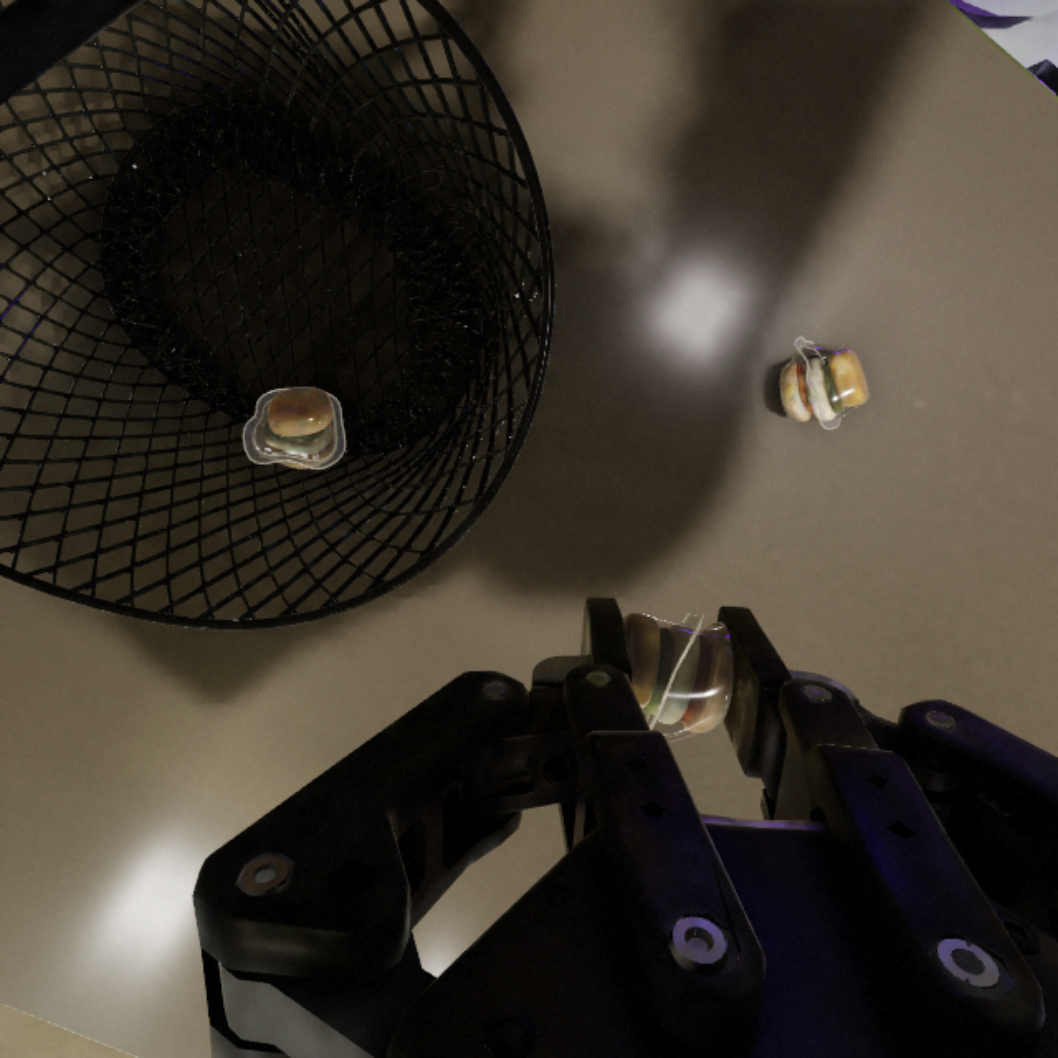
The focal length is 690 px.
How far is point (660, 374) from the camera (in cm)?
27.9
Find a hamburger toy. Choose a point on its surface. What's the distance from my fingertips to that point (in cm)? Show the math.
Where the fingertips would meet: pixel (662, 641), depth ≈ 16.8 cm
Hamburger toy: pixel (820, 372), depth ≈ 25.4 cm
Ahead = object depth - fingertip depth = 25.4 - 16.8 = 8.6 cm
Right of the fingertips ≈ 7.6 cm
Down from the fingertips ≈ -8.5 cm
Total distance = √(ahead² + right² + down²) = √(8.6² + 7.6² + (-8.5)²) = 14.3 cm
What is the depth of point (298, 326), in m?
0.273
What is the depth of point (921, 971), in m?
0.065
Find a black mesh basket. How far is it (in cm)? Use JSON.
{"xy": [496, 95], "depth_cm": 15.1}
